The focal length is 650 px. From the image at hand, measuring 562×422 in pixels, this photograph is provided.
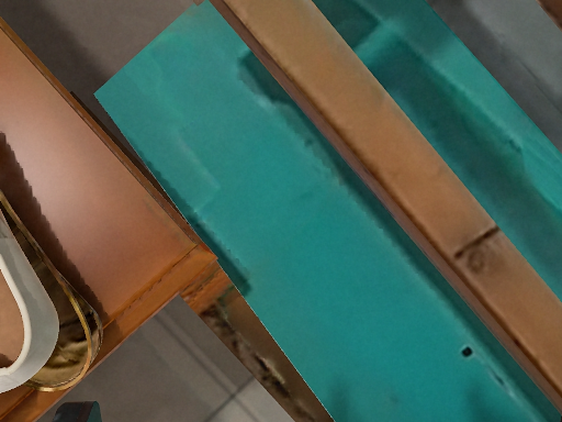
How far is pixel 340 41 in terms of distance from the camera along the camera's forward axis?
1.173 ft

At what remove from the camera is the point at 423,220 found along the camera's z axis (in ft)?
1.19

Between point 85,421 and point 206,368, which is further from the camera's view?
point 206,368

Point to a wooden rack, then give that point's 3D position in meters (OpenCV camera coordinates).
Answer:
[305, 75], at (0.013, -0.073, 0.353)

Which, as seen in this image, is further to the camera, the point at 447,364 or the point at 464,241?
the point at 447,364

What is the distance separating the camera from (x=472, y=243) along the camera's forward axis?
0.37m

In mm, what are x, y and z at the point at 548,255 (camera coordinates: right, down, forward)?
(245, 41, 598)

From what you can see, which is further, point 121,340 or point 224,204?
point 224,204

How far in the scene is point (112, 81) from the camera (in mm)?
549

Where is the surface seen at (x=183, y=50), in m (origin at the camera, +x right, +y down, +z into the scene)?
(-0.083, -0.138, 0.558)

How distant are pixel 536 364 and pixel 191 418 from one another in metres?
0.88

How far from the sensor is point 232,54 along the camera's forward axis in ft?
1.85

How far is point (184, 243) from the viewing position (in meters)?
0.42

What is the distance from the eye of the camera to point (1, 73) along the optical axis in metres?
0.41

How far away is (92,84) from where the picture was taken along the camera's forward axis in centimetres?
116.9

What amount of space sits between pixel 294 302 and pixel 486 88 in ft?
0.87

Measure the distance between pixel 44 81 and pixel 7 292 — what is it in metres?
0.14

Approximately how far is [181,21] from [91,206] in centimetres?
21.9
